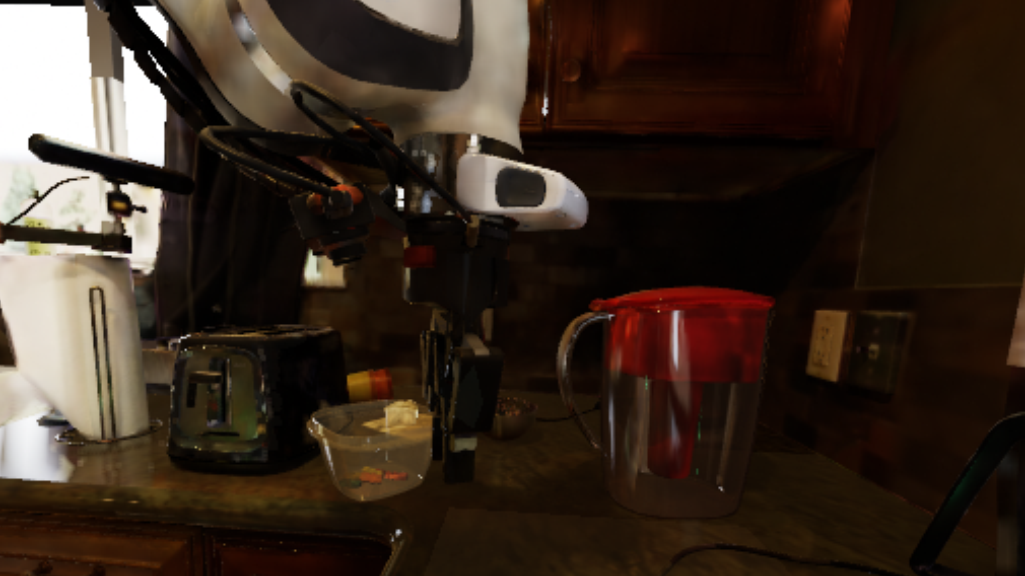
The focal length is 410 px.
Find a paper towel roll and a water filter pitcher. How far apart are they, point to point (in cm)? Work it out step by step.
Paper towel roll: pixel (23, 291), depth: about 58.4 cm
Water filter pitcher: pixel (685, 357), depth: about 44.4 cm
Gap in the image plane: about 87.6 cm
Depth gap = 58.4 - 44.4 = 14.0 cm
Straight-line distance = sqrt(gap in the image plane^2 + depth gap^2) = sqrt(87.6^2 + 14.0^2) = 88.7 cm
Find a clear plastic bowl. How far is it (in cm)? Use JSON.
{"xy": [386, 453], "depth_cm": 47.8}
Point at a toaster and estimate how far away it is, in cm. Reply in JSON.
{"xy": [220, 396], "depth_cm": 55.1}
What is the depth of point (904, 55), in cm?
60.1
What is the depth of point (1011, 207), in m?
0.46
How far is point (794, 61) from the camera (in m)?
0.61
